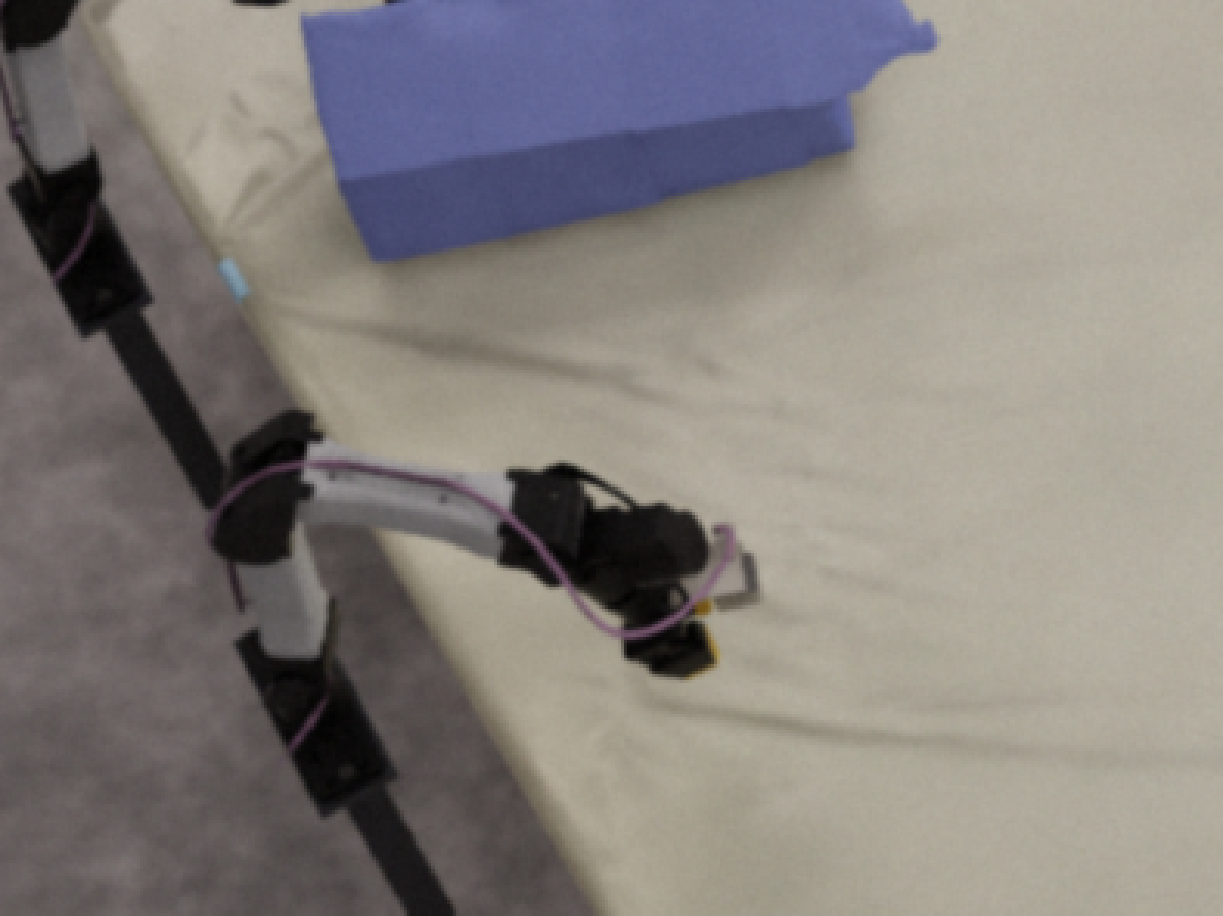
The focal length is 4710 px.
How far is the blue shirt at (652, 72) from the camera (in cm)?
449.8
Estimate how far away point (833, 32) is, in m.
4.470
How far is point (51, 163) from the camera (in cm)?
458.4
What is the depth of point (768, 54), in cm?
447.2
